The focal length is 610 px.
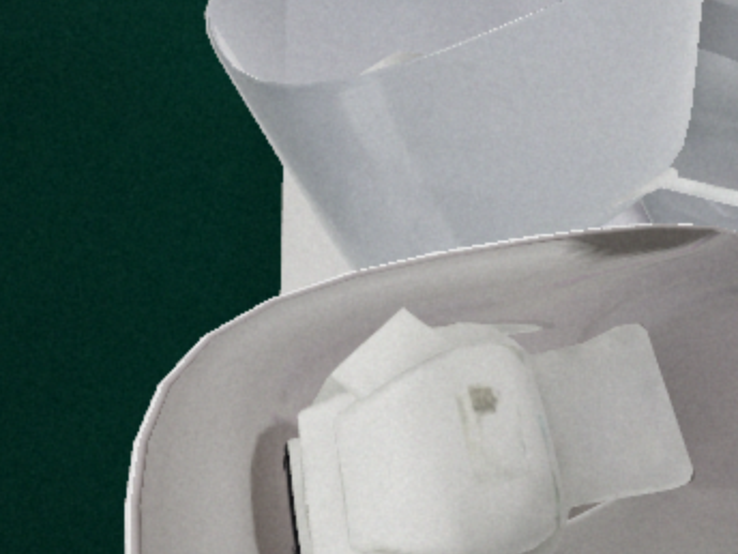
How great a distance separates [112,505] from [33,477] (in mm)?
45

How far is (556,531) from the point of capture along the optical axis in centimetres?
23.4

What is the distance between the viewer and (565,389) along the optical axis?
10.02 inches

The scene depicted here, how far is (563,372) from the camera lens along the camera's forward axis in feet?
0.84

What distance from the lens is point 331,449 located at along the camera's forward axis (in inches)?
8.78

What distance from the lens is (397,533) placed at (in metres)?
0.21

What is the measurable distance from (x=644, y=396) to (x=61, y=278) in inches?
14.62

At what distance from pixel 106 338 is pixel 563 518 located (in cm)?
31.1

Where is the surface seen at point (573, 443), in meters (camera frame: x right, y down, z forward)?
(0.088, 0.070, 0.246)

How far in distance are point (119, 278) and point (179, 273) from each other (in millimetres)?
35

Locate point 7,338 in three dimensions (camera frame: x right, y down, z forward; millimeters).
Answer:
(-198, 32, 444)

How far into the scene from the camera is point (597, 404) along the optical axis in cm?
25.7

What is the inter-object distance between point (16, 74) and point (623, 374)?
0.51 m

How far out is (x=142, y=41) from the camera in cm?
55.8

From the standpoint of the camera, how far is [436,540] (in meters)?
0.21

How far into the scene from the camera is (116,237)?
0.47 m

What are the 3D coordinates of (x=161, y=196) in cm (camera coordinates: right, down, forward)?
(-13.3, -6.0, 48.6)
